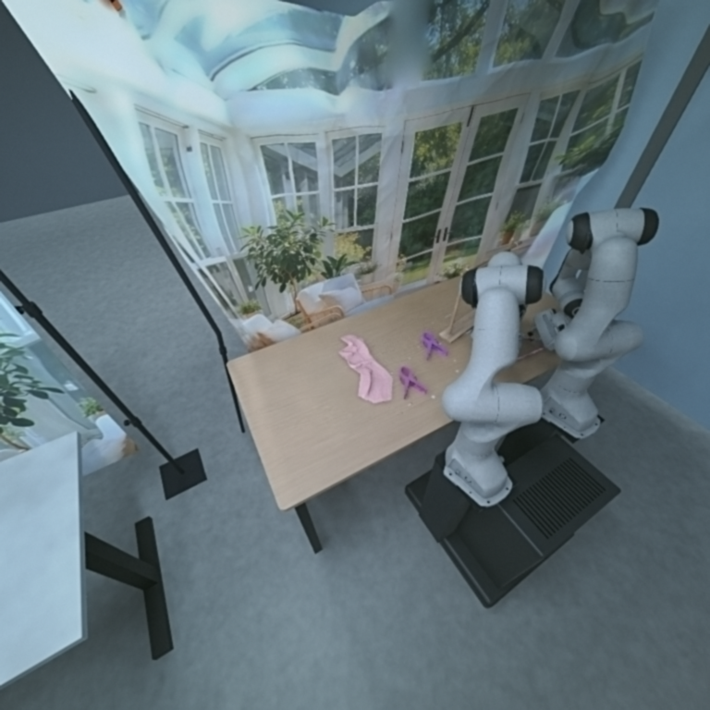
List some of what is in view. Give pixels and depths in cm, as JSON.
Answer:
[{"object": "pink towel", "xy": [370, 369], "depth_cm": 142.6}, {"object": "wooden rack", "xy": [456, 331], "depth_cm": 156.7}]

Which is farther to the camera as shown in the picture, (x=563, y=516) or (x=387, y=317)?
(x=387, y=317)

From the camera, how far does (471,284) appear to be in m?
0.931

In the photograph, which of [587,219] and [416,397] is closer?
[587,219]

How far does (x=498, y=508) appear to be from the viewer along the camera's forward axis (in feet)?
3.725

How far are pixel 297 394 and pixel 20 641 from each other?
97.5 centimetres

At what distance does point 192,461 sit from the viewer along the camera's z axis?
196.7cm

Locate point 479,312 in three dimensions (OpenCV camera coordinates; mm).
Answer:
(318, -110, 869)

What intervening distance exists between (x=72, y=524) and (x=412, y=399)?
118.4 centimetres

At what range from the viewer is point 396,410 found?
1299mm

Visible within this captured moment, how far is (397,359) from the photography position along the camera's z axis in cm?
147.9

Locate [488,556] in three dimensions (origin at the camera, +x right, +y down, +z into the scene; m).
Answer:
(0.528, 0.799, 1.345)

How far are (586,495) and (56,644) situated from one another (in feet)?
5.167

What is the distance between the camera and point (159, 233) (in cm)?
107.9

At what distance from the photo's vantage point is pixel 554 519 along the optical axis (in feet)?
3.606

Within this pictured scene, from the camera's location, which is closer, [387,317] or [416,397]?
[416,397]

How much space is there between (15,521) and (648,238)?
2055 millimetres

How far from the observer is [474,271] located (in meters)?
0.944
